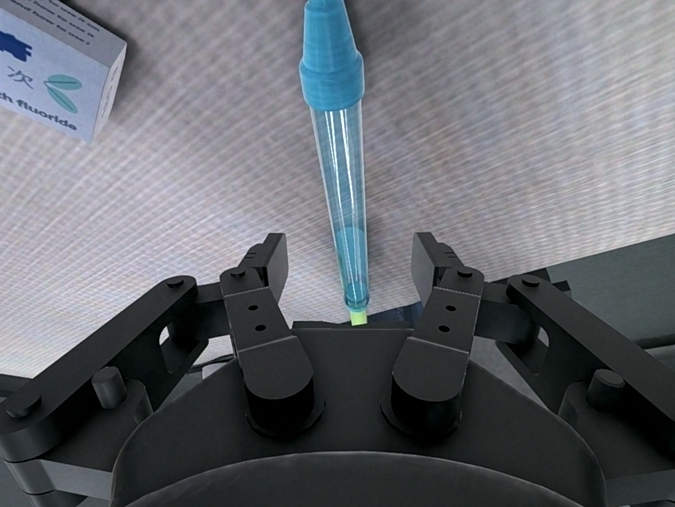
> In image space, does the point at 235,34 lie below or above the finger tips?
above
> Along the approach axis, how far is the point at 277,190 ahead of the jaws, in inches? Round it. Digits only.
4
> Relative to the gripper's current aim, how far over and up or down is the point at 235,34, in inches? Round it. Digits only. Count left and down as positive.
2, -4
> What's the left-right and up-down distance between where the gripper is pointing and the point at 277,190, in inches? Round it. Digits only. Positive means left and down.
2, 0
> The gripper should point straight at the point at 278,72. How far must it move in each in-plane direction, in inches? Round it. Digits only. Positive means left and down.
2, -3
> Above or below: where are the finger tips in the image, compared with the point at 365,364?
above
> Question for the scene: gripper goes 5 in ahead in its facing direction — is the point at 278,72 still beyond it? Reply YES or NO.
NO
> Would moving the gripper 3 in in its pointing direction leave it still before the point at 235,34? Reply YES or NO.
NO
